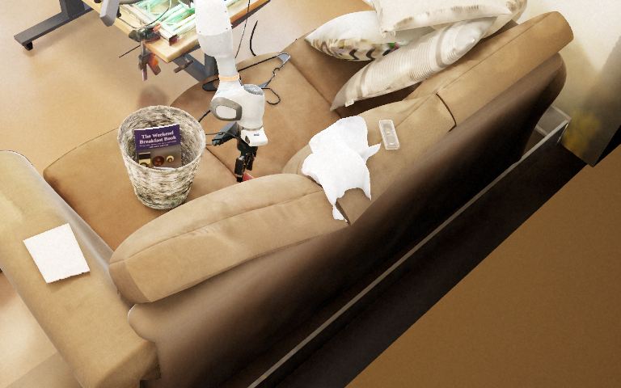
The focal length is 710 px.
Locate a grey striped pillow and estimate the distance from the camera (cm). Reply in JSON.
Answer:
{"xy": [407, 64], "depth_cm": 260.7}

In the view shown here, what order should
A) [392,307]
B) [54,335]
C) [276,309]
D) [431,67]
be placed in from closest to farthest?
[54,335] → [276,309] → [431,67] → [392,307]

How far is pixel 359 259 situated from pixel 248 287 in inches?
25.36

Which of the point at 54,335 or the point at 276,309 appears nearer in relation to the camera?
the point at 54,335

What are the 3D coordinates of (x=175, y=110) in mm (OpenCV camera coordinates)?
(-451, -279, 2359)

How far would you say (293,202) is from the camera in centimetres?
204.6

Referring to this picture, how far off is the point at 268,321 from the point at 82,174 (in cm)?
82.7

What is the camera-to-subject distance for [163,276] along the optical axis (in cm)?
179.7

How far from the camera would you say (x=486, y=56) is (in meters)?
2.47

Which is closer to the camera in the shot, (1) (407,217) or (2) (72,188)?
(2) (72,188)

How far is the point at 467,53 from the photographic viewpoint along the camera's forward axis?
259.9 cm

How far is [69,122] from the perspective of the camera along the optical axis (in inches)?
128.02

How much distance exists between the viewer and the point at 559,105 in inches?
132.15

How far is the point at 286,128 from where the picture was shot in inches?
107.93

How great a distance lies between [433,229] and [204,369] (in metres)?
1.26

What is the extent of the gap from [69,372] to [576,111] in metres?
2.46

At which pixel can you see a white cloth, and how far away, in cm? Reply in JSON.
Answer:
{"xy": [348, 143], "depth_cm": 217.9}

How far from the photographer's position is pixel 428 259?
298.9 centimetres

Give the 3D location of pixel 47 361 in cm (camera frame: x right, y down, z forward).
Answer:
(-95.1, 60.6, 256.1)

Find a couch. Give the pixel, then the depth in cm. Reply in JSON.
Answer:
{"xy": [173, 246], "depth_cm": 183.0}

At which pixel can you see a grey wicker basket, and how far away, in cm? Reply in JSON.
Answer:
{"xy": [149, 188], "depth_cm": 231.3}
